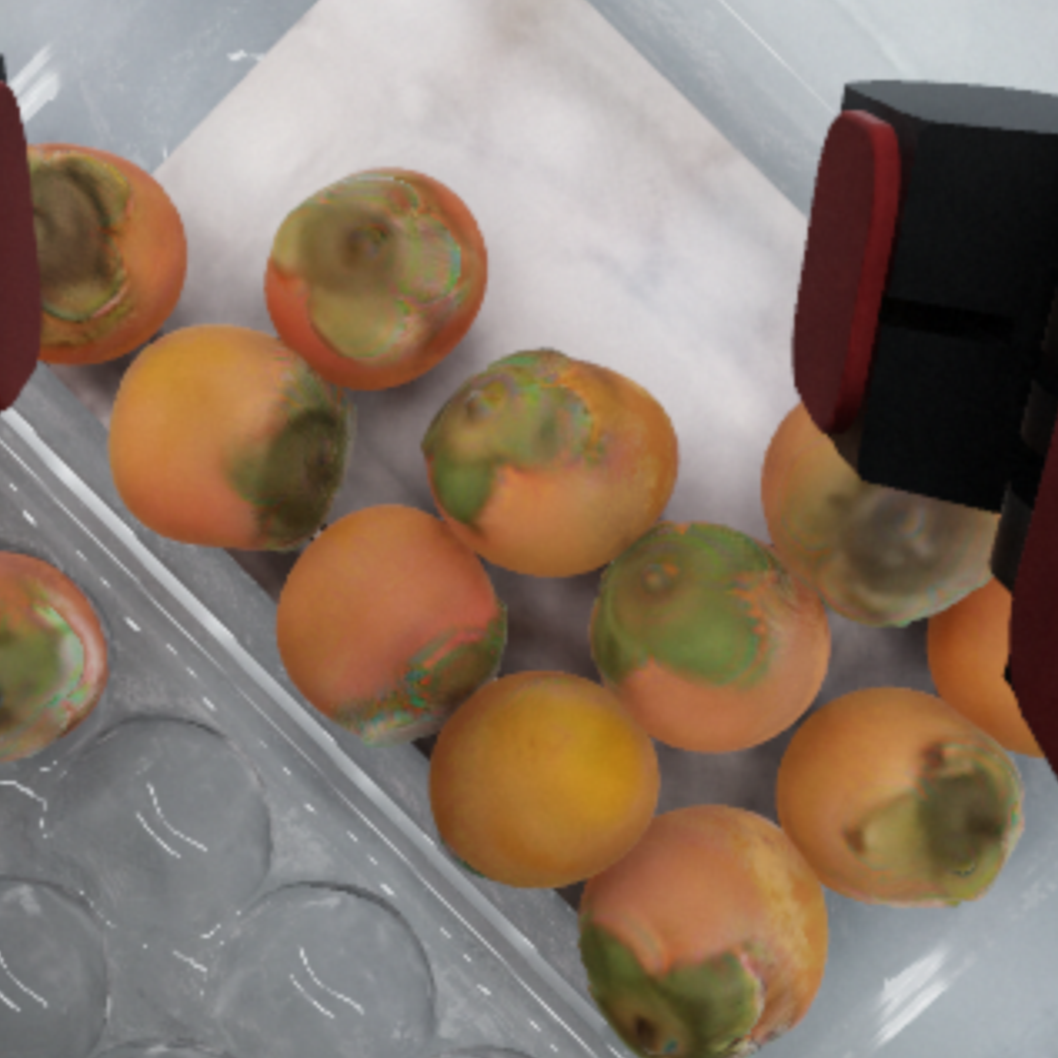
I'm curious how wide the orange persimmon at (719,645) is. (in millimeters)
42 millimeters
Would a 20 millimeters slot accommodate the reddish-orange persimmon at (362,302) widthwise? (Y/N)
N
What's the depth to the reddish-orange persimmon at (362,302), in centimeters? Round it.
21 centimeters
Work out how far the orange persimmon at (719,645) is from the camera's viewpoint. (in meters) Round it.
0.21 meters
